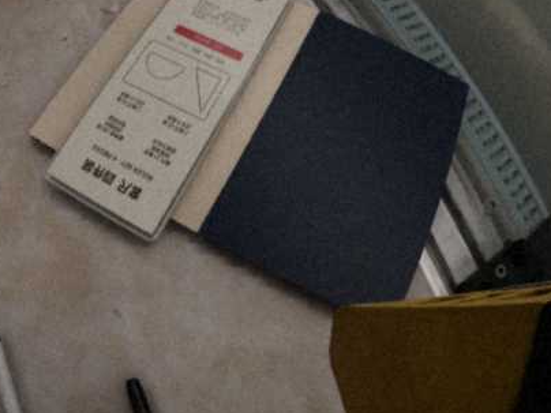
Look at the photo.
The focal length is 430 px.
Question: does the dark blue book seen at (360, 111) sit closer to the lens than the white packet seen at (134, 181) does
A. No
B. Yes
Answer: A. No

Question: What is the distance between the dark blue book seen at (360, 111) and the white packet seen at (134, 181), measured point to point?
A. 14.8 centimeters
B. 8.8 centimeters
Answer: A. 14.8 centimeters

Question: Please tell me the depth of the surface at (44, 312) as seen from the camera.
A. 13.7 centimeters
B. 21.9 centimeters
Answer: B. 21.9 centimeters

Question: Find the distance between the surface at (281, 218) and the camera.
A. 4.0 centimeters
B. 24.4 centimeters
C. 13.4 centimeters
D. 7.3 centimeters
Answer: B. 24.4 centimeters

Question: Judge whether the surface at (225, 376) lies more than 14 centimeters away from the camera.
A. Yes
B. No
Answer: A. Yes

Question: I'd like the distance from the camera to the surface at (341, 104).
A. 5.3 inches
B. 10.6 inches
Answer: B. 10.6 inches

